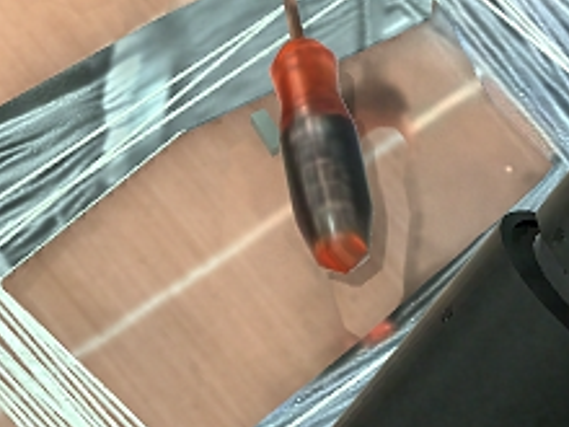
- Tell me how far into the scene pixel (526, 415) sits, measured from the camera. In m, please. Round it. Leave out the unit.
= 0.6
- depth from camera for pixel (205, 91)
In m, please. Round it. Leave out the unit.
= 1.3
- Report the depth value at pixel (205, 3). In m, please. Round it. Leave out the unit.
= 1.3
